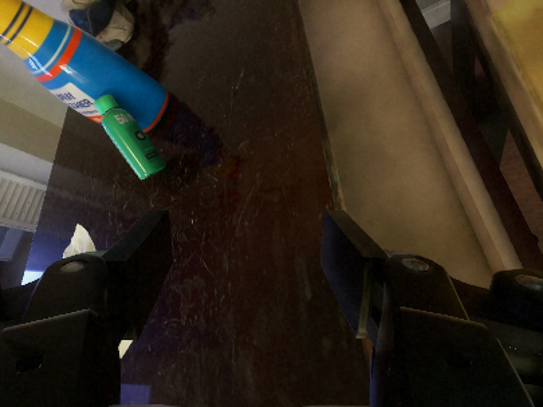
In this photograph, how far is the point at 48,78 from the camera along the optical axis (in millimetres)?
288

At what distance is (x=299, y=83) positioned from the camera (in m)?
0.281

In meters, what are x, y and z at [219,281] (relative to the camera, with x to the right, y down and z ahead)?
(-0.046, 0.066, 0.258)

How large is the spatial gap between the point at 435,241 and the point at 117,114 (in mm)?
342

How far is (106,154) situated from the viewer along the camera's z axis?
42.0 cm

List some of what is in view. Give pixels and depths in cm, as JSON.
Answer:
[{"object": "small green bottle", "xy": [130, 131], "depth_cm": 30.4}, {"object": "spray bottle", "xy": [77, 67], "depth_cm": 28.3}]

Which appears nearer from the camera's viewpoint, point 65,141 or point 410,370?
point 410,370

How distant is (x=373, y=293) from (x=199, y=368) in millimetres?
219

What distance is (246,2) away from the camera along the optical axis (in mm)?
366

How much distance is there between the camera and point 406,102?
1.157 ft

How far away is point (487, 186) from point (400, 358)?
0.239 meters

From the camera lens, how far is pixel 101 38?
472 millimetres

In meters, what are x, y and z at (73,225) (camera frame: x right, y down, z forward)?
(-0.283, 0.031, 0.404)

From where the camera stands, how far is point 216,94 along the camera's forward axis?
1.107 feet

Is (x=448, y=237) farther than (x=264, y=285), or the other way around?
(x=448, y=237)

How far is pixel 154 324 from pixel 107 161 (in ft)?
0.835

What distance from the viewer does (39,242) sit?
1.435 ft

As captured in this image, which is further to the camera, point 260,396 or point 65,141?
point 65,141
